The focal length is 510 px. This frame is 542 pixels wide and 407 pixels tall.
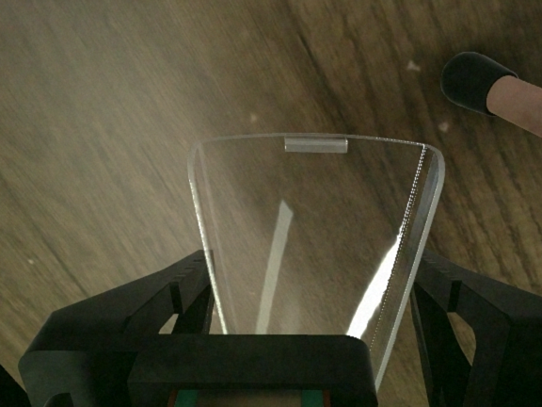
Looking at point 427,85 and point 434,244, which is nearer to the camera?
point 427,85

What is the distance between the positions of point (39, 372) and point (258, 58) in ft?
0.415

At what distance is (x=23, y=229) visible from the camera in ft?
0.740

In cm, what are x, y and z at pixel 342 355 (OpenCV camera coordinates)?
(1.4, 2.9, 9.9)

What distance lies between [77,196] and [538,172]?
0.186 metres

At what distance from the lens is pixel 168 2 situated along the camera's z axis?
0.183 meters

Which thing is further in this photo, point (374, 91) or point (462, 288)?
point (374, 91)

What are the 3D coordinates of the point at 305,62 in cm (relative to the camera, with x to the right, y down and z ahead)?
(1.3, -5.1, 18.7)

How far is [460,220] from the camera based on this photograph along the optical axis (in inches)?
8.16

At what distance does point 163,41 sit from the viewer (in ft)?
0.619

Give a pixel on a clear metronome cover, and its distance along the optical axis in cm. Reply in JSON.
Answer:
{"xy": [359, 203], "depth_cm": 17.2}

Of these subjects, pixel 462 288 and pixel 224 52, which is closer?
pixel 462 288

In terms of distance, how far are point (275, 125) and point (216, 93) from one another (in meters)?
0.025

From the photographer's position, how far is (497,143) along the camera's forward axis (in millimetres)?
193

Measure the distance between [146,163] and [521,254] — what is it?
0.160m

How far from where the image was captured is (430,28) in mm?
179

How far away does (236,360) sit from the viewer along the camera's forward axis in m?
0.099

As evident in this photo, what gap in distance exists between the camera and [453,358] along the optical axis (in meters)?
0.156
